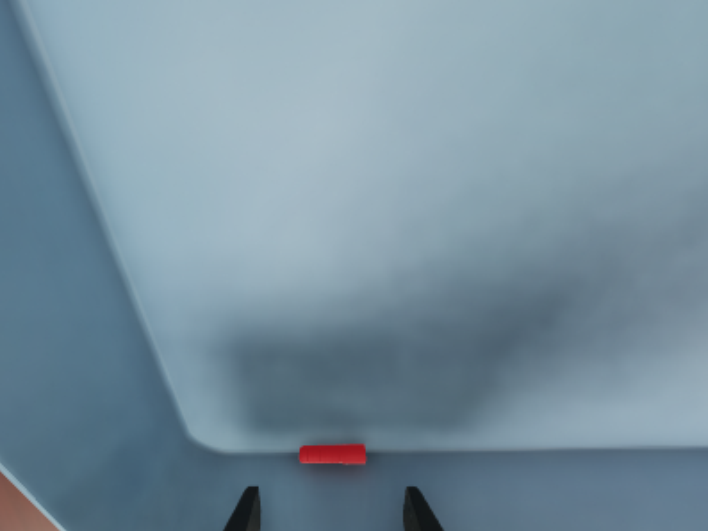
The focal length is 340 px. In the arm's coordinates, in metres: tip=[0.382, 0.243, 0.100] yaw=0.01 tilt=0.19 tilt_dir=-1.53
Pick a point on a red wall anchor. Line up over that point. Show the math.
Red wall anchor: at (321, 453)
Going straight down, the gripper lands at: (330, 410)
Gap right in the image ≈ -0.003 m
Gap up in the image ≈ -0.021 m
Image right, in the arm's axes = (cos(yaw), sin(yaw)) = (cos(0.01), sin(0.01)) = (1.000, 0.010)
Image up, in the arm's axes = (-sin(yaw), cos(yaw)) = (-0.010, 1.000)
Move = gap right × image right + gap up × image up = -0.003 × (1.000, 0.010) + (-0.021) × (-0.010, 1.000) = (-0.003, -0.021) m
Goal = tip + move = (0.382, 0.243) + (-0.003, -0.021) = (0.379, 0.222) m
Distance to move = √((-0.003)² + (-0.021)²) = 0.021 m
Lined up to begin with (within 0.02 m)? 0.021 ≥ 0.02, so no
